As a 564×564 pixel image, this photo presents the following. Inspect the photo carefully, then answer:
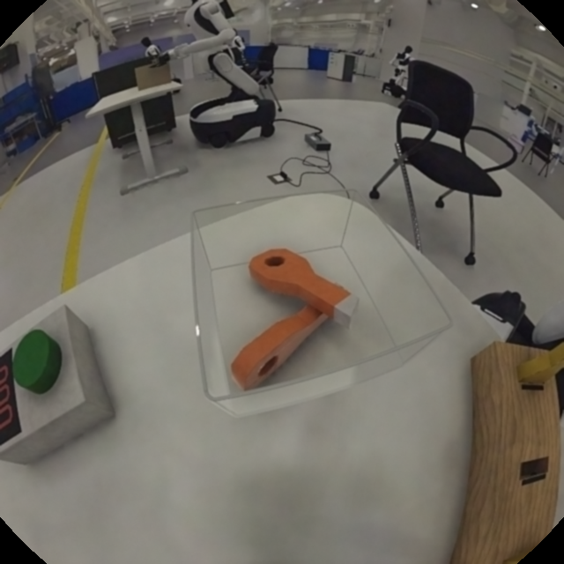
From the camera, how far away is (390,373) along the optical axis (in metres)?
0.113

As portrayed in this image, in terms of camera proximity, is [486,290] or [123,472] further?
[486,290]

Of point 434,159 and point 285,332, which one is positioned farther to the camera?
point 434,159

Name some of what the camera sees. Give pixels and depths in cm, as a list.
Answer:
- holder [518, 438]: 6.3 cm
- timer [70, 384]: 7.6 cm
- chair [434, 108]: 94.4 cm
- yellow bar [525, 373]: 7.7 cm

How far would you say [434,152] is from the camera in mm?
956

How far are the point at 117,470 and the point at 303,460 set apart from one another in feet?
0.286

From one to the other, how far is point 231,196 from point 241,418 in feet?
4.673

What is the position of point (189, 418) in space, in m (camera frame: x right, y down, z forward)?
(-0.042, 0.062, 0.098)

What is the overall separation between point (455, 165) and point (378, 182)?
0.490m

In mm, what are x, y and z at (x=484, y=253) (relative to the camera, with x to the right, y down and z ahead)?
(1246, -176, 1203)

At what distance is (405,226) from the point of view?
1.287 meters

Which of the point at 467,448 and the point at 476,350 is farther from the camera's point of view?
the point at 476,350

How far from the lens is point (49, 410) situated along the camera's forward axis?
0.067 meters

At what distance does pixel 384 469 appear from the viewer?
8.4 centimetres

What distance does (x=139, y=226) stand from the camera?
1.213 metres

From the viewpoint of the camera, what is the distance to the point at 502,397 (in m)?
0.077

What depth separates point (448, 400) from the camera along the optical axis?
0.331 feet

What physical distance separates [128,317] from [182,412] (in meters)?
0.066
